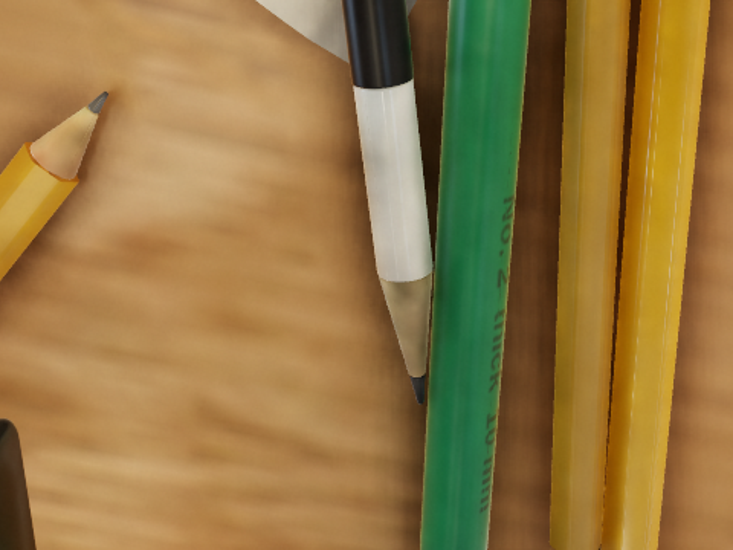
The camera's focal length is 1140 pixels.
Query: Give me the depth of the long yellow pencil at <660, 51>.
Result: 13.5 centimetres.
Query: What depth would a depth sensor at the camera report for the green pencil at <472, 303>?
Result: Somewhere near 14.5 centimetres.
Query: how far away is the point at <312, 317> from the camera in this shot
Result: Close to 15.8 centimetres.
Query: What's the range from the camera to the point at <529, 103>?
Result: The camera is 14.7 centimetres from the point at <529, 103>.
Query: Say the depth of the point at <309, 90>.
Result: I'd say 14.7 centimetres.
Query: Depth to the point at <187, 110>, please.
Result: Roughly 14.8 centimetres.
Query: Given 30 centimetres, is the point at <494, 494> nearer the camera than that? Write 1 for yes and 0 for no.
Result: 1
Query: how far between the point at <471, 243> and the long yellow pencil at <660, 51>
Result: Around 3.2 centimetres.
